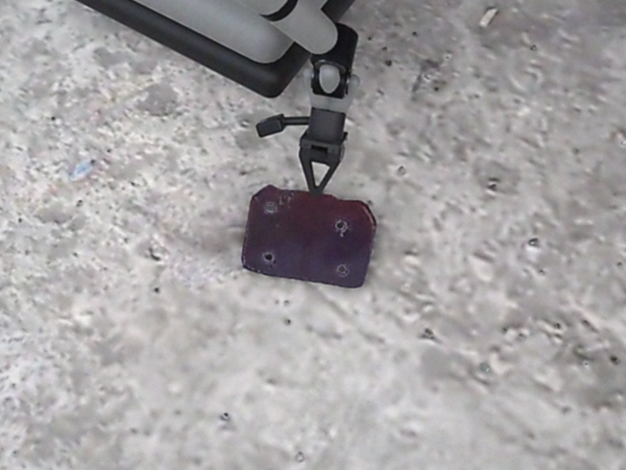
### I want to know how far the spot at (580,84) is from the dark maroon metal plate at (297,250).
Approximately 0.60 m

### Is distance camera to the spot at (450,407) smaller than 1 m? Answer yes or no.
No

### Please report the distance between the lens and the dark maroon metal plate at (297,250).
Approximately 1.66 m

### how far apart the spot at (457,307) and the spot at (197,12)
Approximately 0.63 m

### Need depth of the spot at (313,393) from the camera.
Approximately 1.56 m

